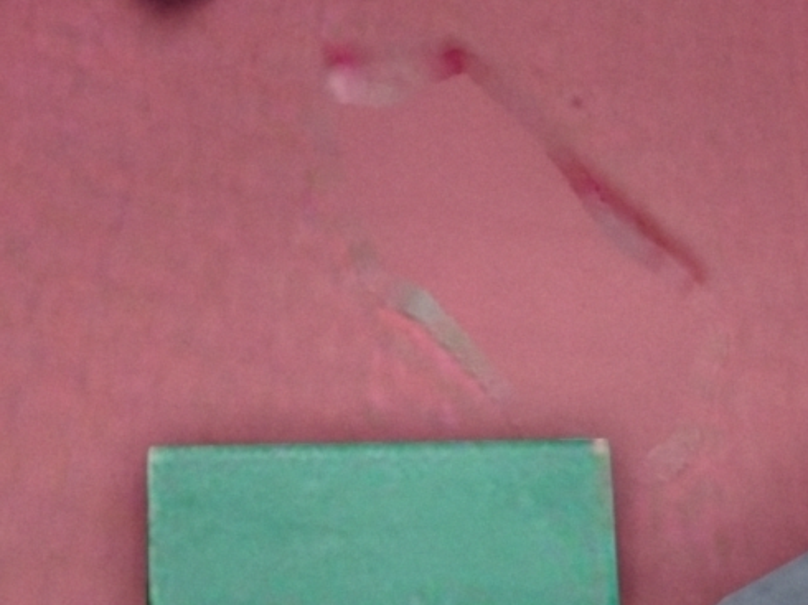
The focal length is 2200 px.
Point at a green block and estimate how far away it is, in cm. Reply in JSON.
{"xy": [263, 561], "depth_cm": 28.9}
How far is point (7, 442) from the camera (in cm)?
30.3
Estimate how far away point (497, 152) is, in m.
0.33
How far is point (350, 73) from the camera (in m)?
0.33
